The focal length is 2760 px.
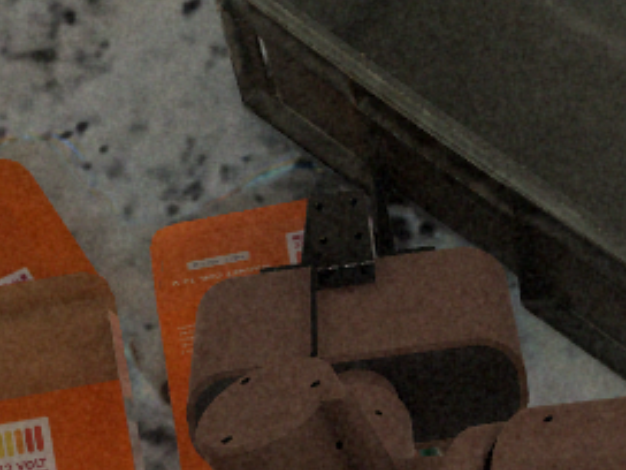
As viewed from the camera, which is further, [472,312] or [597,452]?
[472,312]

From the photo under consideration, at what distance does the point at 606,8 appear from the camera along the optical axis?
1499 millimetres

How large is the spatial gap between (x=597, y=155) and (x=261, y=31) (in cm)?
19.8

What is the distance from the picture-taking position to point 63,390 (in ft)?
4.396

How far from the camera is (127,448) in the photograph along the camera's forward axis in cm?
133.6

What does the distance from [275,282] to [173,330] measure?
0.369ft

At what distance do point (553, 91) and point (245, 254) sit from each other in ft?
0.649

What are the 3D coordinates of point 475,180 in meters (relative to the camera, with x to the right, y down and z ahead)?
(0.079, -0.026, 1.340)

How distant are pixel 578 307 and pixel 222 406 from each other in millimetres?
370

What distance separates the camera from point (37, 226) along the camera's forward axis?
143.8cm

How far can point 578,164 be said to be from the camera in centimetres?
145.7

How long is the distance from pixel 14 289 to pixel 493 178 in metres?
0.243

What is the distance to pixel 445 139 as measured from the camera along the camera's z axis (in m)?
1.307

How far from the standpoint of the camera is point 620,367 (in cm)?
139.9

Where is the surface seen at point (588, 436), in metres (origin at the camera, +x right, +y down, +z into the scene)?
(0.098, 0.072, 0.985)

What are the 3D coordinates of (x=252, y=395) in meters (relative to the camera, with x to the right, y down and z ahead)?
(-0.024, 0.062, 1.073)

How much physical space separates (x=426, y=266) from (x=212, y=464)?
255 millimetres

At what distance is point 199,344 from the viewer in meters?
1.261

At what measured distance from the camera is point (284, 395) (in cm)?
106.0
